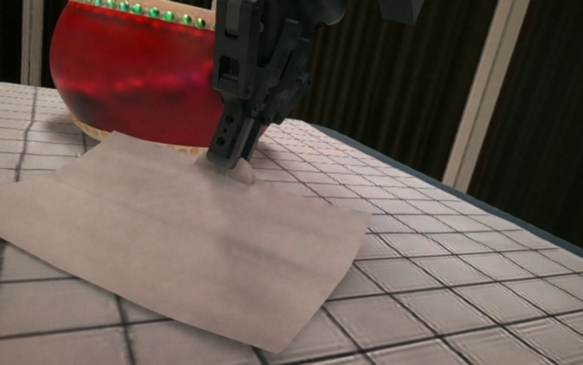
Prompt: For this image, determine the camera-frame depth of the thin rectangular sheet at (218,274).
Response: 22.8 cm

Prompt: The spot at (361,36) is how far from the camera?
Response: 83.7 cm

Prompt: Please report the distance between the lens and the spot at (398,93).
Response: 84.2 cm

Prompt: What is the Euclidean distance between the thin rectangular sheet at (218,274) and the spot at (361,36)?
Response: 71.0 cm

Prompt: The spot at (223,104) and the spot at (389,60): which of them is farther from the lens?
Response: the spot at (389,60)

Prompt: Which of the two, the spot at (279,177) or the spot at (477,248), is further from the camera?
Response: the spot at (279,177)

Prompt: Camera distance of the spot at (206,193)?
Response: 29.5 cm

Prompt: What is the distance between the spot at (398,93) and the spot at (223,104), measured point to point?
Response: 60.7 cm

